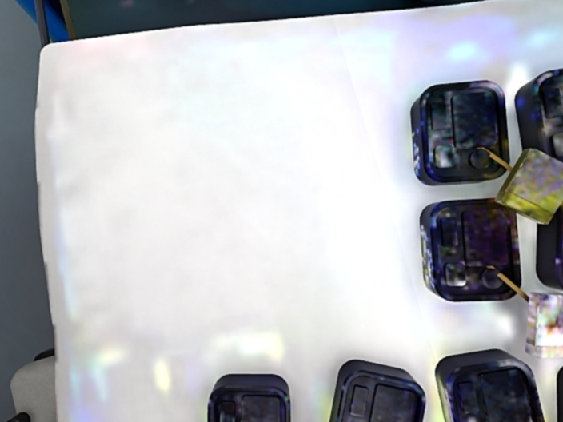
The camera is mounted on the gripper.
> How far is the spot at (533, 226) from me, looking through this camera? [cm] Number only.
14.3
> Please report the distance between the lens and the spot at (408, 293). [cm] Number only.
14.4
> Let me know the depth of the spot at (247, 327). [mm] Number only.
143
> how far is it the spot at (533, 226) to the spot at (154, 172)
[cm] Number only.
20.1
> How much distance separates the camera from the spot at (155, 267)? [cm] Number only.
14.5
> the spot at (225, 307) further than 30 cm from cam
No.
